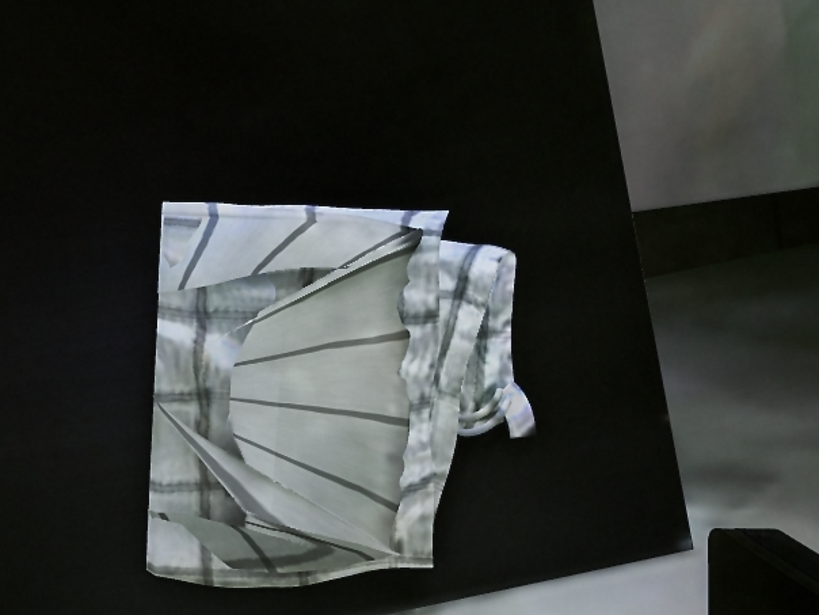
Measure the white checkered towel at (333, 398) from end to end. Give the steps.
Actual size ≈ 14.8 cm
Endpoints: (154, 392), (530, 406)
Apparent size = √((530 − 154)² + (406 − 392)²) = 376 px
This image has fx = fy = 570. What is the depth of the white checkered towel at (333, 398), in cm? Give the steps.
Depth = focal length × actual size / apparent size = 570 × 14.8 / 376 = 22.4 cm
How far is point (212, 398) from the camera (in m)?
0.222
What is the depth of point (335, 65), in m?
0.222
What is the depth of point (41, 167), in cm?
22.3
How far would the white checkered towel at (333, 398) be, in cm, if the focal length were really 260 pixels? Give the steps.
Depth = focal length × actual size / apparent size = 260 × 14.8 / 376 = 10.2 cm
